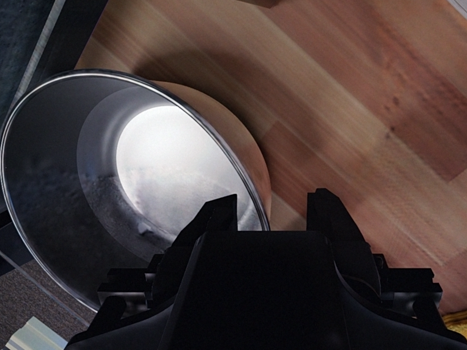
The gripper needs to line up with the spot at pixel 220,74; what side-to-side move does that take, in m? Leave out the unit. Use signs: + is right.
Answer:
-0.023
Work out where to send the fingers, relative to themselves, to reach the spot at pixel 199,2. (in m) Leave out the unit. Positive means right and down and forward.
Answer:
[-0.030, -0.078, +0.042]
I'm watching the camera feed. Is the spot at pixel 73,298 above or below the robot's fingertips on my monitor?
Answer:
below
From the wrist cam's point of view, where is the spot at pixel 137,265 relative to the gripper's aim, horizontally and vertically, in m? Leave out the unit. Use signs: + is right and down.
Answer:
[-0.072, +0.047]
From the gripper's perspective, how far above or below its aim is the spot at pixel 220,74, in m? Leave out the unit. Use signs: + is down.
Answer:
-0.049
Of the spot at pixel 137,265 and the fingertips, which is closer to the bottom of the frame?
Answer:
the spot at pixel 137,265
